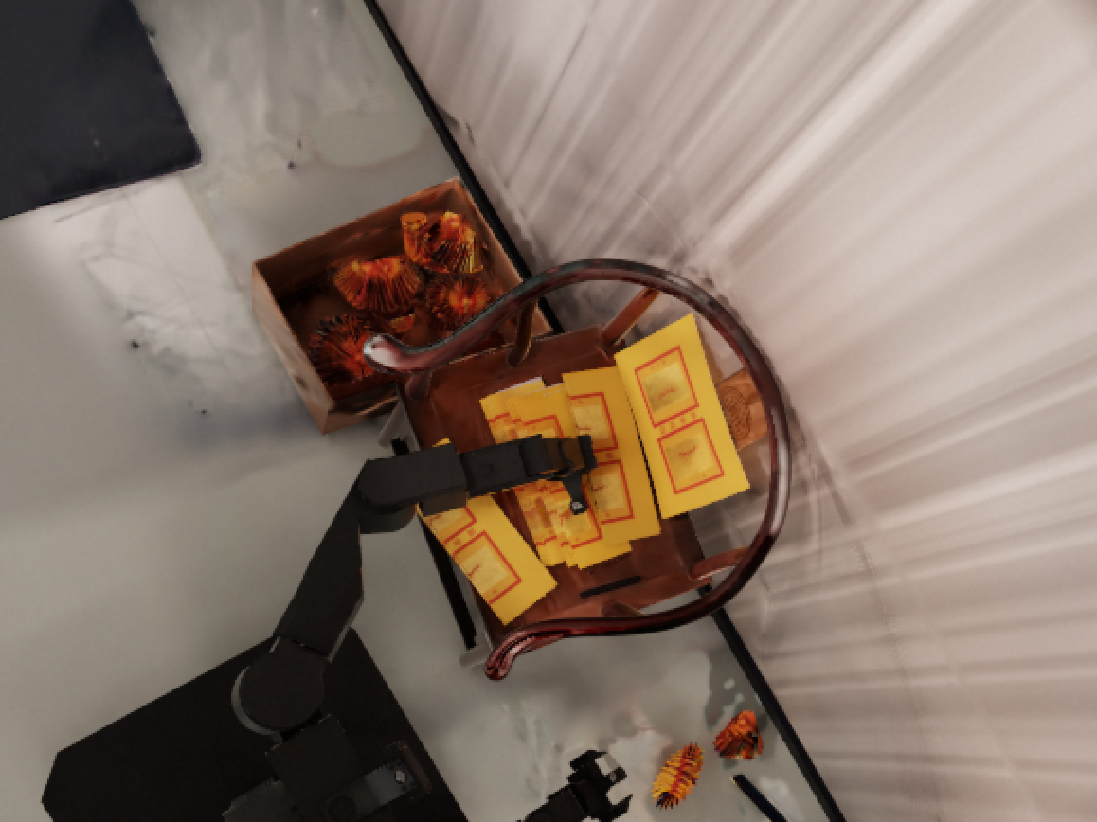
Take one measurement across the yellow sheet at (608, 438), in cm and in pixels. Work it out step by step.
Physical size ≈ 33.4 cm
Endpoints: (593, 373), (633, 539)
Apparent size = √((633 - 593)² + (539 - 373)²) = 171 px
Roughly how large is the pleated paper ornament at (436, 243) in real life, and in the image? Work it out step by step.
Physical size ≈ 14.9 cm
Endpoints: (404, 243), (479, 243)
Apparent size = 479 - 404 = 75 px
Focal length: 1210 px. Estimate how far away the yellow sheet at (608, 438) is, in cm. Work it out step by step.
Depth = focal length × physical size / apparent size = 1210 × 33.4 / 171 = 236.3 cm
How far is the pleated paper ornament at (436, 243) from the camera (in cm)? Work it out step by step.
Depth = focal length × physical size / apparent size = 1210 × 14.9 / 75 = 240.4 cm
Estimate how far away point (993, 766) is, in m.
2.160
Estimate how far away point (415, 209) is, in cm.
254.2
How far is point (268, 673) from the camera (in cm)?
180.9
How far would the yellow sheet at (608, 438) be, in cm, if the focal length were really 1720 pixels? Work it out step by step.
Depth = focal length × physical size / apparent size = 1720 × 33.4 / 171 = 336.0 cm
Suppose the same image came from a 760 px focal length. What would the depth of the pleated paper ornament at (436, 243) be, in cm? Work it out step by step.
Depth = focal length × physical size / apparent size = 760 × 14.9 / 75 = 151.0 cm
